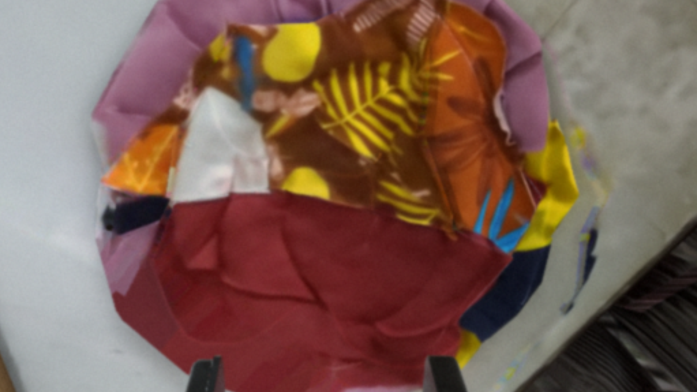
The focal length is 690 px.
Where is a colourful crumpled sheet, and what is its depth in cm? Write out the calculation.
Location: (239, 122)
Endpoints: (98, 191), (577, 191)
Size in the image = 577 - 98 = 479 px
Actual size ≈ 20.6 cm
Depth = focal length × actual size / size in the image = 690 × 20.6 / 479 = 29.7 cm
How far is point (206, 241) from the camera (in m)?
0.296
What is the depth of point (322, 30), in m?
0.255
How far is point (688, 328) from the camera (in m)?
0.559
